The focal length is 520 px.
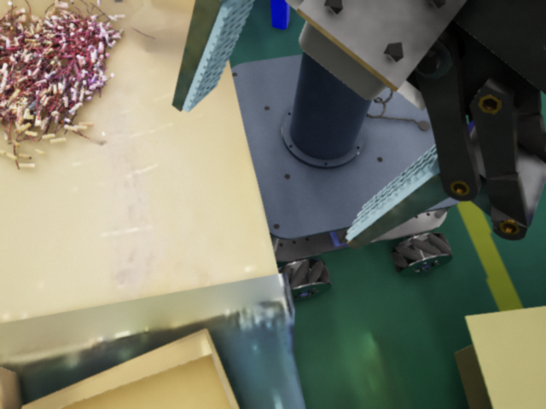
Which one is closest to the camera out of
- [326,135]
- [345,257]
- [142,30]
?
[142,30]

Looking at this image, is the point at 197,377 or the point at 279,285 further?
the point at 279,285

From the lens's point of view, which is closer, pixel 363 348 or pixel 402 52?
pixel 402 52

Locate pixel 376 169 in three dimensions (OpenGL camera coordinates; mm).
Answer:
(234, 80, -1184)

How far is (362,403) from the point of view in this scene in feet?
3.98

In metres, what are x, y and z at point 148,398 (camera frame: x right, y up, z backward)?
(-0.113, -0.177, -0.479)

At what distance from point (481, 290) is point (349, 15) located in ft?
4.52

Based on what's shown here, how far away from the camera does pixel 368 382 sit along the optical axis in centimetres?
123.5

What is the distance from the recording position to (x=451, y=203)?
1.16m

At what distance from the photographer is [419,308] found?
1.32m

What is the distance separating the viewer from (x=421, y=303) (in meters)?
1.33

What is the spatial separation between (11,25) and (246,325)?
487mm

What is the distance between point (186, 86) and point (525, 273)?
1.39 meters

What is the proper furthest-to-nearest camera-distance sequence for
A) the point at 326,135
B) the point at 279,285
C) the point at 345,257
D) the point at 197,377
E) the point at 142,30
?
the point at 345,257, the point at 326,135, the point at 142,30, the point at 279,285, the point at 197,377

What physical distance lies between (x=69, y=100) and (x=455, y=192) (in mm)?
539

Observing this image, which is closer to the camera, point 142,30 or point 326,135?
point 142,30

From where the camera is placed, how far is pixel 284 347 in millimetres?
512

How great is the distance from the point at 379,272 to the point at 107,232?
932mm

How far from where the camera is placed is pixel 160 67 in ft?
2.15

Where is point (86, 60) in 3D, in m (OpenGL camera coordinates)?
(-0.222, 0.172, -0.624)

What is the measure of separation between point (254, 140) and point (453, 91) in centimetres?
105.9

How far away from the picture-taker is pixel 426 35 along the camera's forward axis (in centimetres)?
11.2

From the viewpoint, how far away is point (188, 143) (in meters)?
0.61
